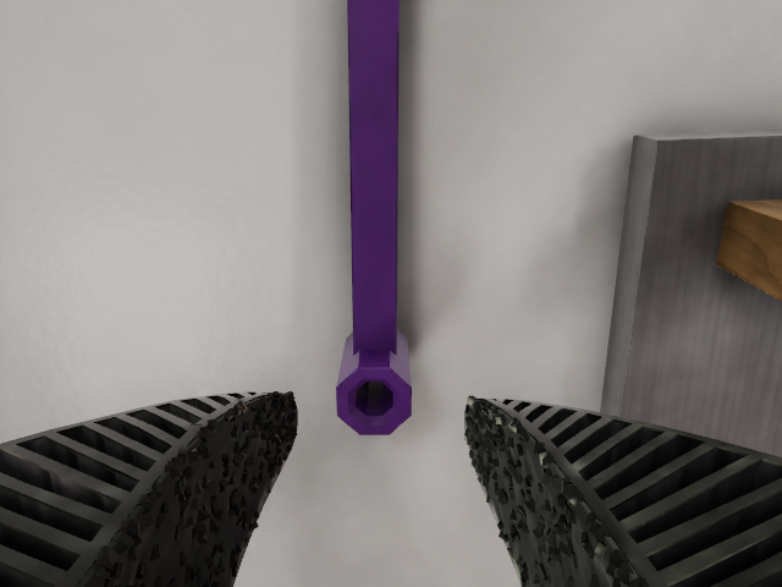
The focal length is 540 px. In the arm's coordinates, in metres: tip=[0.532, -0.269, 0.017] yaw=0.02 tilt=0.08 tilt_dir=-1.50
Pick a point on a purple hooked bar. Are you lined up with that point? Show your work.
Purple hooked bar: at (361, 391)
Where the gripper would land: (382, 333)
Offset right in the image ≈ -0.004 m
Offset up in the image ≈ -0.004 m
Image right, in the arm's axes = (cos(yaw), sin(yaw)) = (cos(0.02), sin(0.02)) = (1.000, 0.020)
Image up, in the arm's axes = (-sin(yaw), cos(yaw)) = (-0.020, 1.000)
Move = offset right × image right + offset up × image up = -0.004 × (1.000, 0.020) + (-0.004) × (-0.020, 1.000) = (-0.004, -0.004) m
Goal = tip + move = (0.532, -0.269) + (-0.004, -0.004) = (0.528, -0.273) m
Distance to move = √((-0.004)² + (-0.004)²) = 0.006 m
Lined up (within 0.02 m)? 0.006 < 0.02, so yes
